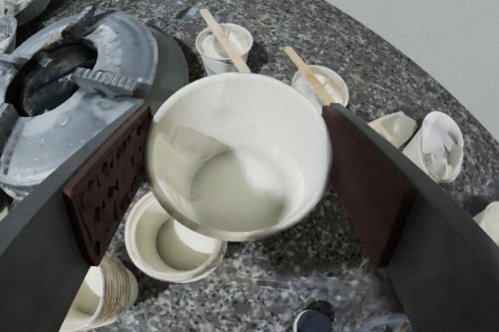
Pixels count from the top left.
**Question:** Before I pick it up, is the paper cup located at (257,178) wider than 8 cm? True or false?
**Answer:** false

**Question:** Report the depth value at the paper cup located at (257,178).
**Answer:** 12.3 cm

